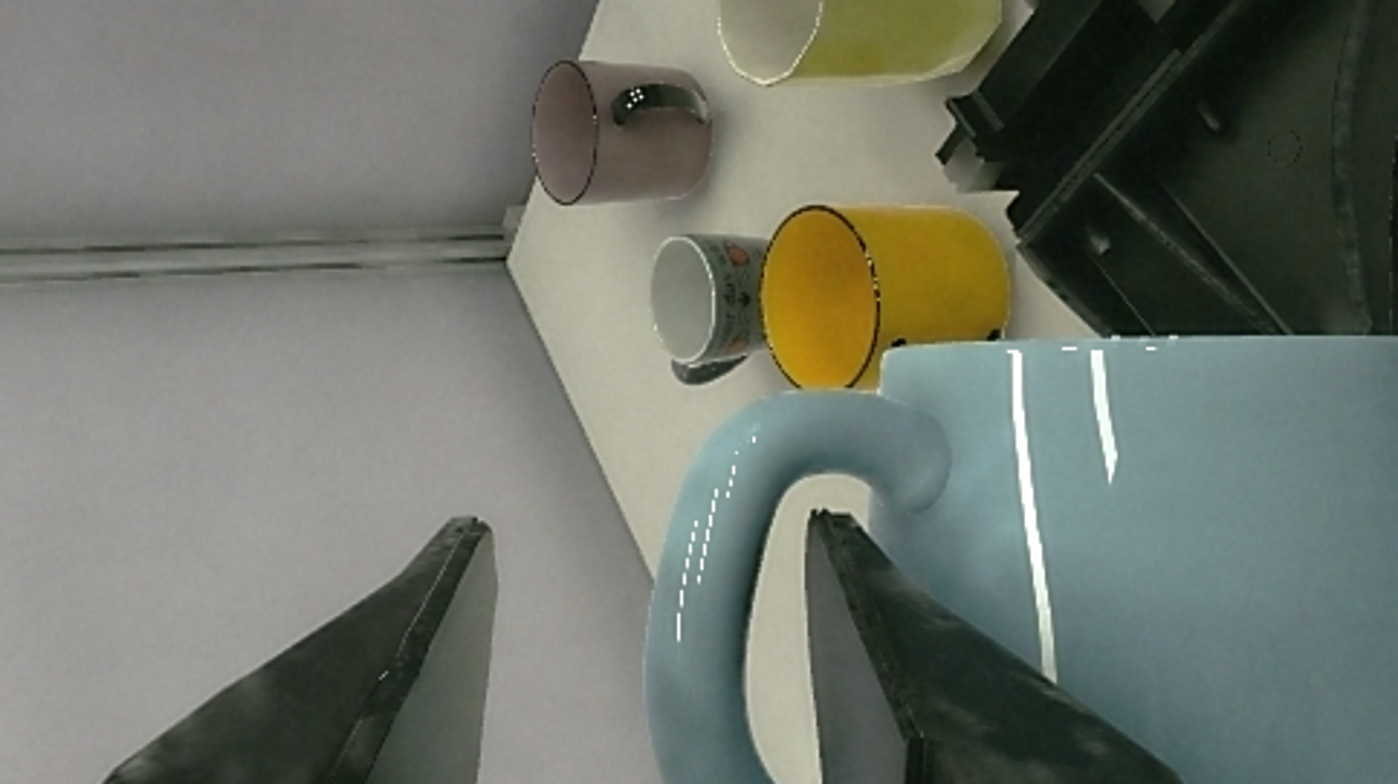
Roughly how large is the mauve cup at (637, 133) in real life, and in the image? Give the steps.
Physical size ≈ 12.0 cm
Endpoints: (532, 133), (711, 133)
Size in the image = 711 − 532 = 179 px
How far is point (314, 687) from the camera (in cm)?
13.4
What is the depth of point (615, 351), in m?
0.942
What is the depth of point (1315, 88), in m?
0.216
